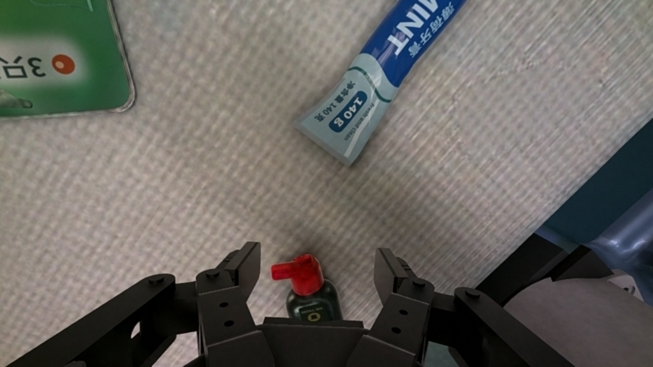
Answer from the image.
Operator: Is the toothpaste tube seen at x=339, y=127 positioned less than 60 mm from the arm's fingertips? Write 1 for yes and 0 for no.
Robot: 0
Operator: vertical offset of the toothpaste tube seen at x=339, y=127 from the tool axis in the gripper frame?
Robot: It's 79 mm up.
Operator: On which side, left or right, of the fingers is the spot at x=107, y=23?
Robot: That's left.
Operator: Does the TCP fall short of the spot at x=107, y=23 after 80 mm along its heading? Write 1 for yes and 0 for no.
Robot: 0
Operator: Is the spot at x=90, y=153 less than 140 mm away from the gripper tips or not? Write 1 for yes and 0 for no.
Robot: 0
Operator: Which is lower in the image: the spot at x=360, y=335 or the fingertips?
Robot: The spot at x=360, y=335 is lower in the image.
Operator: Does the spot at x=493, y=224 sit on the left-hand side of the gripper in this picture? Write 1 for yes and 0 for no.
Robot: 0
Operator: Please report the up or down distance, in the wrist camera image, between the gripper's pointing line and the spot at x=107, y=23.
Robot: I'd say 149 mm up.
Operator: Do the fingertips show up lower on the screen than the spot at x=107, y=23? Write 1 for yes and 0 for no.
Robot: 1.
